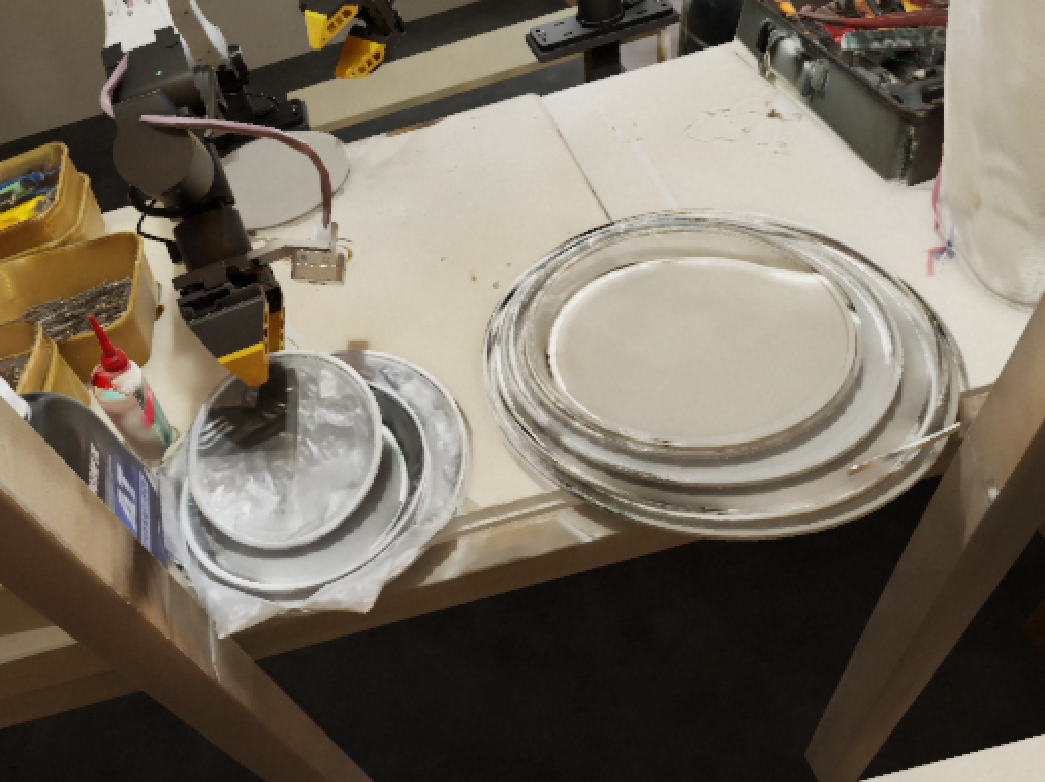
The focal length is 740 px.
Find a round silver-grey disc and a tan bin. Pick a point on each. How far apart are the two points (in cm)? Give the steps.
Round silver-grey disc: at (326, 435), depth ≈ 60.4 cm
Tan bin: at (81, 211), depth ≈ 87.8 cm
Gap in the image plane ≈ 39.5 cm
Depth gap = 87.8 − 60.4 = 27.4 cm
Distance = √(gap in the image plane² + depth gap²) = √(39.5² + 27.4²) = 48.1 cm
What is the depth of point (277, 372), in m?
0.636
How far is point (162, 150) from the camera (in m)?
0.521
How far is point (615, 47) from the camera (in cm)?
110.3
